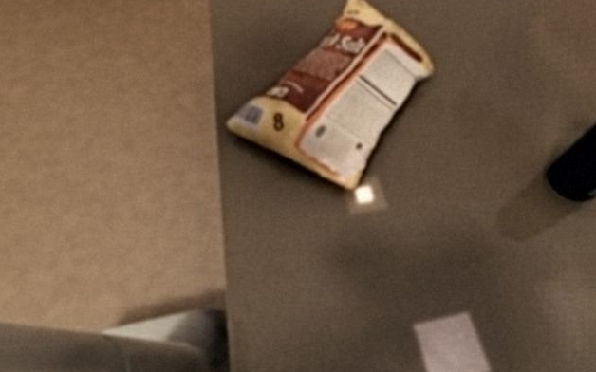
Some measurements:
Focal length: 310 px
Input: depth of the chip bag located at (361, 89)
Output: About 38.8 centimetres.
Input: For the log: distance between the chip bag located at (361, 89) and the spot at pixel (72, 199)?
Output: About 140.5 centimetres.
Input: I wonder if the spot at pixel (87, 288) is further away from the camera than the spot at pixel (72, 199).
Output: No.
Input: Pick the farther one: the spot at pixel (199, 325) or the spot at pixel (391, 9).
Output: The spot at pixel (199, 325).
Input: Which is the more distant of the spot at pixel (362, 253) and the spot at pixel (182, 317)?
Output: The spot at pixel (182, 317).
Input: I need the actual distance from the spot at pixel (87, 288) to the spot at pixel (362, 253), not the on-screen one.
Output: About 121.6 centimetres.
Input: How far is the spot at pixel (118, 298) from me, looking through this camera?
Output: About 114.3 centimetres.
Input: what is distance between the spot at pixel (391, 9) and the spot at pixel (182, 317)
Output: About 85.6 centimetres.
